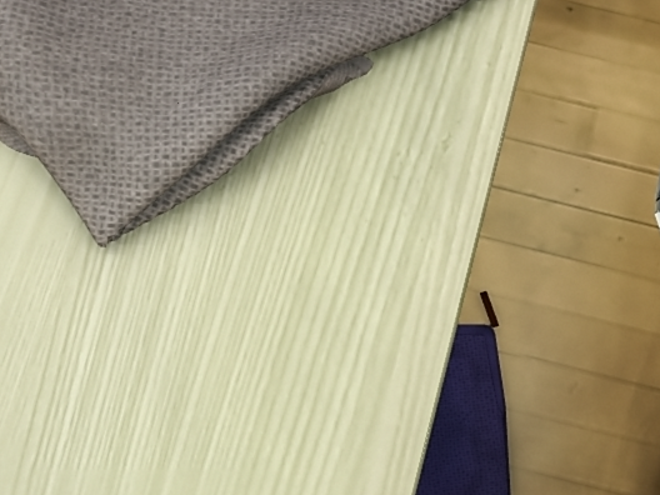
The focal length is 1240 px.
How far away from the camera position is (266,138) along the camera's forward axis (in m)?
0.65

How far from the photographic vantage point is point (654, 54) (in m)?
1.39

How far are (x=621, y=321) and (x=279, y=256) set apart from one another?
30.99 inches

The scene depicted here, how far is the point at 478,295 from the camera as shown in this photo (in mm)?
1344

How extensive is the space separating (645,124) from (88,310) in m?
0.90

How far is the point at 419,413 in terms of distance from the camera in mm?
626

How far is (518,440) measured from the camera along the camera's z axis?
51.93 inches

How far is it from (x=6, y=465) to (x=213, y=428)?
103mm

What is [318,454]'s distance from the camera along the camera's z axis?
0.62 metres

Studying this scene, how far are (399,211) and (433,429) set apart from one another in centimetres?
69.4

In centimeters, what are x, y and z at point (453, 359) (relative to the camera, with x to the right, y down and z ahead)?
(13.1, 11.9, 132.3)

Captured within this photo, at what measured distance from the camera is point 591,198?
1.36m

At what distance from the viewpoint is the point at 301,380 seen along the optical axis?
0.63 meters

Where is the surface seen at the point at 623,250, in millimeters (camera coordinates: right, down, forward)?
(319, 3, 1356)

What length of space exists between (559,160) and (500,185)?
7.1 cm

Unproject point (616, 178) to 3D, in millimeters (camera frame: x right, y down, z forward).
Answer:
(315, -76, 1369)

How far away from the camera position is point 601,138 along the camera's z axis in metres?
1.38
